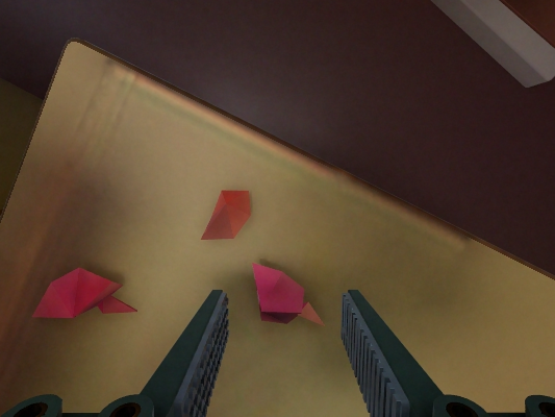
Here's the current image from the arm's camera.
[INFO] sensor-to-spot at pixel <145, 251> distance: 17 cm
[INFO] viewer distance to the spot at pixel <17, 321>: 18 cm
[INFO] depth at the spot at pixel <327, 403>: 18 cm
